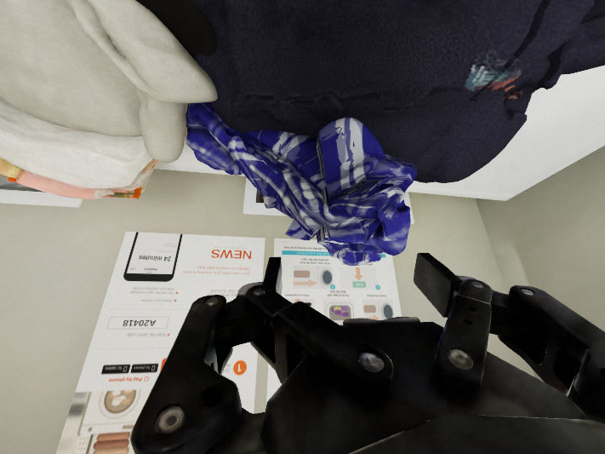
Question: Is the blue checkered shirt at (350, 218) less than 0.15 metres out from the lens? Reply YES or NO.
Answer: NO

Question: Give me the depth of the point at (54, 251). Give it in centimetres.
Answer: It's about 71.4 centimetres away.

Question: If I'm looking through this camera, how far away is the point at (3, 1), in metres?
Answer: The depth is 0.277 metres.

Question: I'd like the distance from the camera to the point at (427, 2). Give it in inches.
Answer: Estimated at 9.3 inches.

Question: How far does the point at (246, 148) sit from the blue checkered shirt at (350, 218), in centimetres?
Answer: My estimate is 16.5 centimetres.

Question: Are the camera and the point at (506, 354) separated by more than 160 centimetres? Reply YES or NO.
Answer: NO

